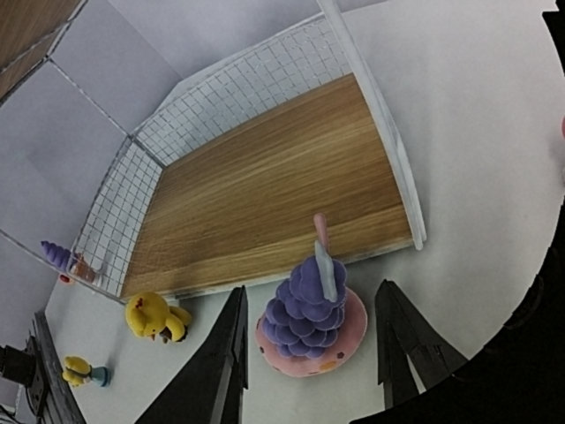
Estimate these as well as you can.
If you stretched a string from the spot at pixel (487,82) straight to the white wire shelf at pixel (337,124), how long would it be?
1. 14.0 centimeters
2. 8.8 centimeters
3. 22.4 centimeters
1.
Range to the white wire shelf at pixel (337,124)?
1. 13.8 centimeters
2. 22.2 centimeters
2.
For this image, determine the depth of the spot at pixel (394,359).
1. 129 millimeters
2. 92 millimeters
2.
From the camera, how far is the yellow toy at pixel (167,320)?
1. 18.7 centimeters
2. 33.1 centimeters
1.
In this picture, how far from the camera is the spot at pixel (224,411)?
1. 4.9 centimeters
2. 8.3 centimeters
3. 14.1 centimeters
2.
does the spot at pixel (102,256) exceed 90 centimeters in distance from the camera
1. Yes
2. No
2.
